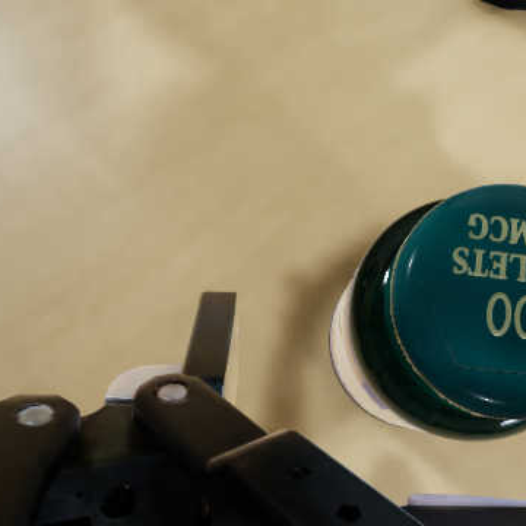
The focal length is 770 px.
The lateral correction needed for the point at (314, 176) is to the left.
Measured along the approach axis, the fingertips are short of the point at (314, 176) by 8 cm.
